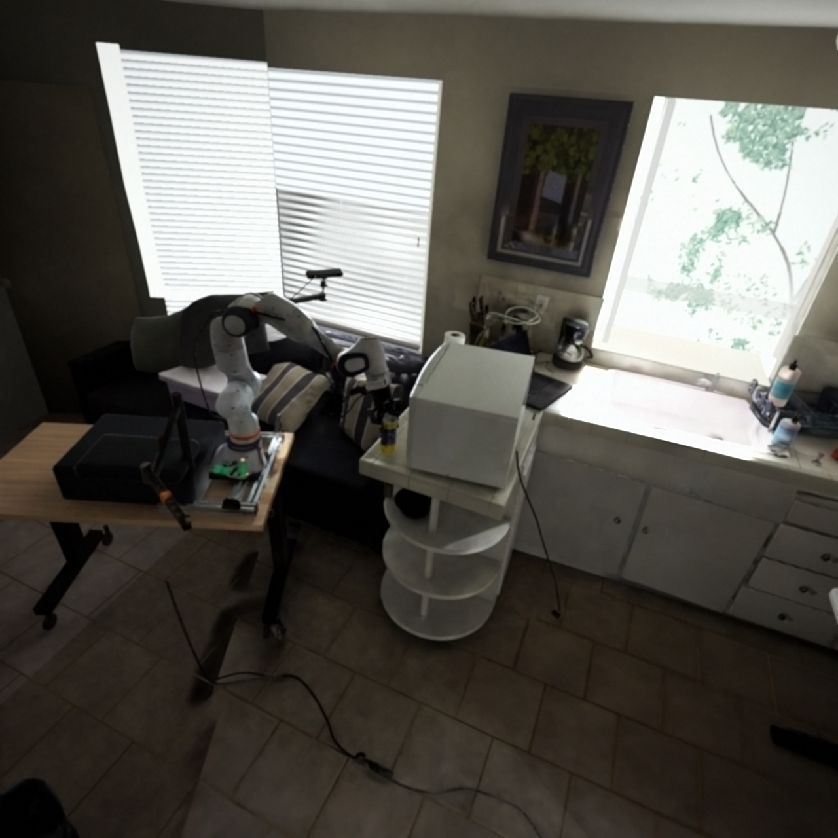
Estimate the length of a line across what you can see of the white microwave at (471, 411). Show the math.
Physical span ≈ 38.6 cm
Edge pixels: (409, 398), (521, 423)
Span in pixels = √((521 − 409)² + (423 − 398)²) = 115 px
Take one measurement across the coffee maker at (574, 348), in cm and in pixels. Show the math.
Physical span ≈ 26.2 cm
Edge pixels: (568, 370), (582, 320)
Span in pixels = √((582 − 568)² + (370 − 320)²) = 52 px
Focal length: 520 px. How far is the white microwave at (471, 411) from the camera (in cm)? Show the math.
Depth = focal length × physical span ÷ span in pixels = 520 × 38.6 ÷ 115 = 174.5 cm
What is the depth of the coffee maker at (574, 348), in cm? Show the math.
Depth = focal length × physical span ÷ span in pixels = 520 × 26.2 ÷ 52 = 262.0 cm
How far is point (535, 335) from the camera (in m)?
2.906
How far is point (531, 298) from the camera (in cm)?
281.8
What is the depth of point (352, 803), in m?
1.839
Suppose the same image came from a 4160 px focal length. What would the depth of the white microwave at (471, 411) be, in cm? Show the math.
Depth = focal length × physical span ÷ span in pixels = 4160 × 38.6 ÷ 115 = 1396.3 cm
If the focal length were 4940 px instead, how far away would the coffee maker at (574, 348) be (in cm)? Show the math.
Depth = focal length × physical span ÷ span in pixels = 4940 × 26.2 ÷ 52 = 2489.0 cm
